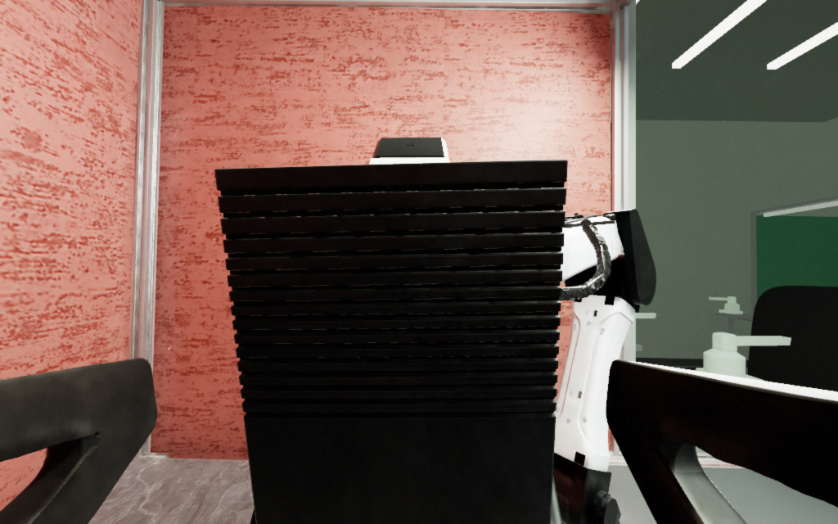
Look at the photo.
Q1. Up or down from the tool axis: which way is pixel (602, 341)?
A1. In the gripper's frame, the vertical direction toward pixel (602, 341) is down.

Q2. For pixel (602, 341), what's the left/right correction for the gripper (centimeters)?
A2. My estimate is 22.6 centimetres right.

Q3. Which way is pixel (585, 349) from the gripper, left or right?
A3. right

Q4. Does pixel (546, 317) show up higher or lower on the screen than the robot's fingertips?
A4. In the photo, pixel (546, 317) appears higher than the robot's fingertips.

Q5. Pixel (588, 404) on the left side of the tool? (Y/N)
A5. N

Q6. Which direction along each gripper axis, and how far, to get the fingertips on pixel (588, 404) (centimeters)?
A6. You'd move 20.0 centimetres right, 19.0 centimetres down and 28.7 centimetres forward.

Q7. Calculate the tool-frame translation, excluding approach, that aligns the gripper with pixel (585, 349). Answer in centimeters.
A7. It's 20.9 centimetres right and 13.9 centimetres down.

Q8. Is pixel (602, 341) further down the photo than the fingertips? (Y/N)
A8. N.

